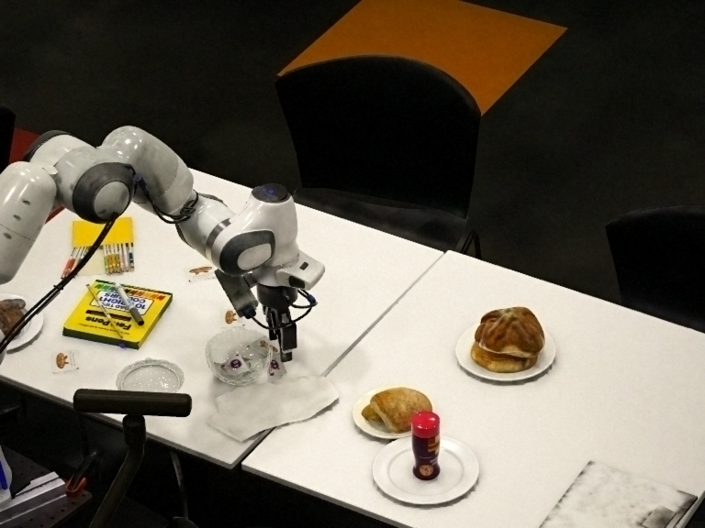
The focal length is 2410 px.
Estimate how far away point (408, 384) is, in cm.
445.0
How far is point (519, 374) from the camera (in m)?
4.448
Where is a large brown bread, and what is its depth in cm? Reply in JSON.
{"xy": [509, 337], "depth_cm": 442.2}
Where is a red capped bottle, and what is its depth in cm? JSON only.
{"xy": [426, 451], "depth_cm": 417.7}
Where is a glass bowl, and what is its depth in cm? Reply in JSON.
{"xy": [242, 337], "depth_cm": 451.9}
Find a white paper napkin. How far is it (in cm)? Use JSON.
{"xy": [295, 399], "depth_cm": 441.7}
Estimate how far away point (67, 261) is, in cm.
480.7
